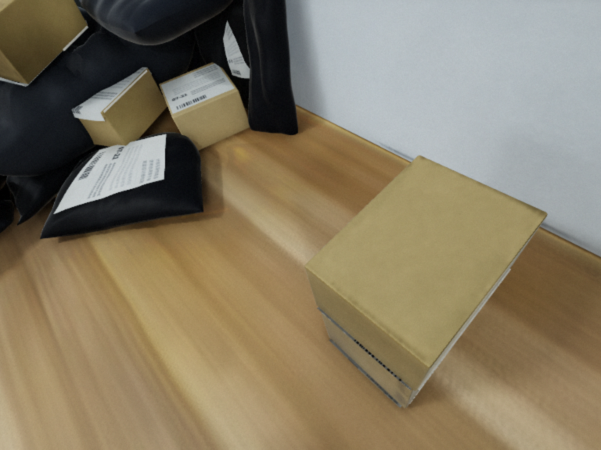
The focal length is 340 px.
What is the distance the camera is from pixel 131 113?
0.490m

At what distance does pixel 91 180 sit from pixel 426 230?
448 mm

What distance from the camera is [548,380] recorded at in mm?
282

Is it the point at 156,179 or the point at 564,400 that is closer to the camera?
the point at 564,400

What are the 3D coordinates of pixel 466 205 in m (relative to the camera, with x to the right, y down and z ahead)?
(0.108, -0.013, 0.224)

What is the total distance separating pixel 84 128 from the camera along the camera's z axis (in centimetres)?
49.0

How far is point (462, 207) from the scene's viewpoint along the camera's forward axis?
224 millimetres

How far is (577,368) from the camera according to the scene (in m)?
0.283

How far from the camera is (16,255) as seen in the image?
0.463m

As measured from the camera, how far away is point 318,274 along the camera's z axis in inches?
8.33

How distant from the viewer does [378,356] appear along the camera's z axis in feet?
0.761

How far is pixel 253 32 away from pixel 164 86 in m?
0.187

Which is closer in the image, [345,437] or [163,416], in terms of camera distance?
[345,437]

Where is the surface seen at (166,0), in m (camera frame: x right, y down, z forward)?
(-0.157, -0.262, 0.388)

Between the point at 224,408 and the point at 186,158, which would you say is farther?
the point at 186,158

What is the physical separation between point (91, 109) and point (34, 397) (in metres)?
0.356

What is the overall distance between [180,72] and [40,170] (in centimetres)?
26.6
